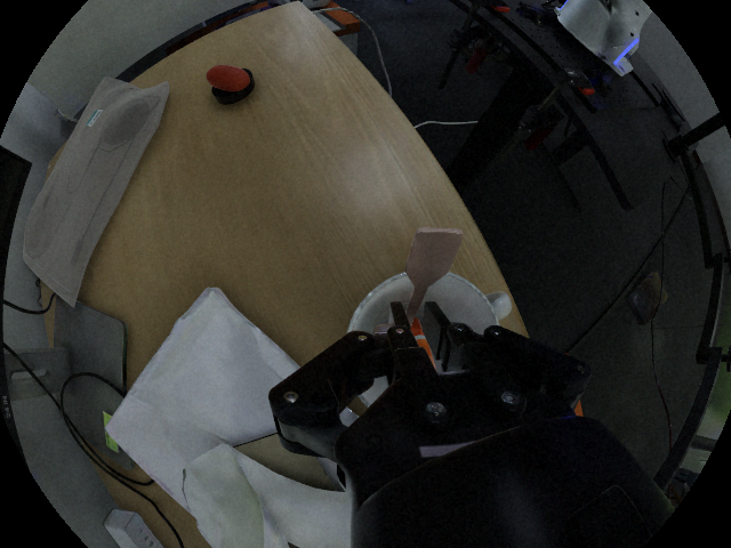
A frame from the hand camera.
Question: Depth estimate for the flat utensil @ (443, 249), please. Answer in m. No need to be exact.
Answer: 0.12 m

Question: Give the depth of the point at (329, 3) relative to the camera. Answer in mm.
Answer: 550 mm

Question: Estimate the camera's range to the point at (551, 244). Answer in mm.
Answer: 1055 mm

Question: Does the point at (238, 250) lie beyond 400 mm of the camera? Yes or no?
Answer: No

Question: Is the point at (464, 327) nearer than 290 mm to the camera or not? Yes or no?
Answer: Yes

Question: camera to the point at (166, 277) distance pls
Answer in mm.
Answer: 265 mm

